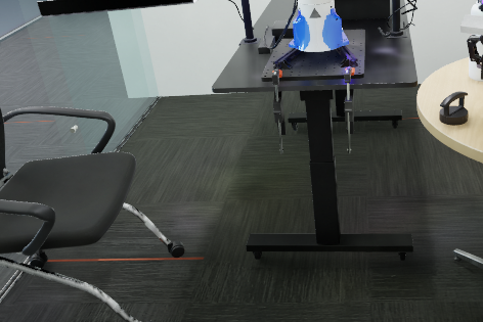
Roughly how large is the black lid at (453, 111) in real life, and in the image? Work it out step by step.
True span ~ 7.7 cm
Edge pixels: (453, 93), (453, 125)
Apparent span = 125 - 93 = 32 px
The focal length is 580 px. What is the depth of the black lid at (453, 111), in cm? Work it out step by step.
Depth = focal length * true span / apparent span = 580 * 7.7 / 32 = 139.6 cm
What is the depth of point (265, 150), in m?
2.826
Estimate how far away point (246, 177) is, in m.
2.610
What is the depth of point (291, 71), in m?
1.740
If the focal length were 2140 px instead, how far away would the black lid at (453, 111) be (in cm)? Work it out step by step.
Depth = focal length * true span / apparent span = 2140 * 7.7 / 32 = 514.9 cm
